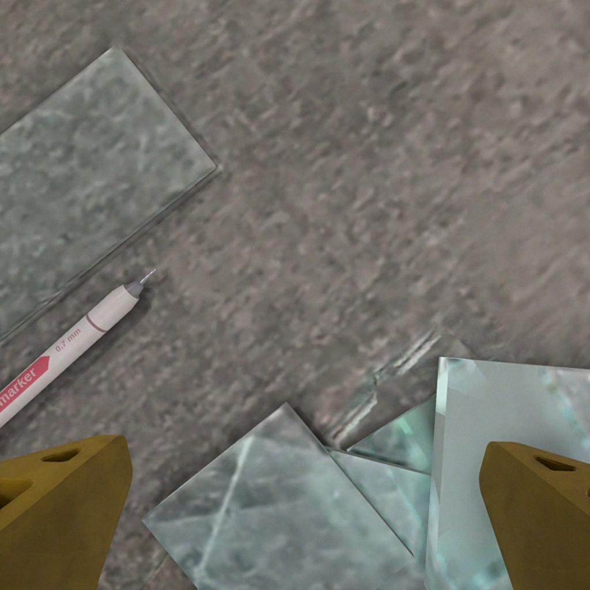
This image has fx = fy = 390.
How far back from the lens is point (157, 509)? 146 mm
Can you estimate how far point (157, 509) is from point (423, 496)? 98 mm
Let me check the distance from the long patterned glass strip at (69, 214) to point (367, 499). 158 mm
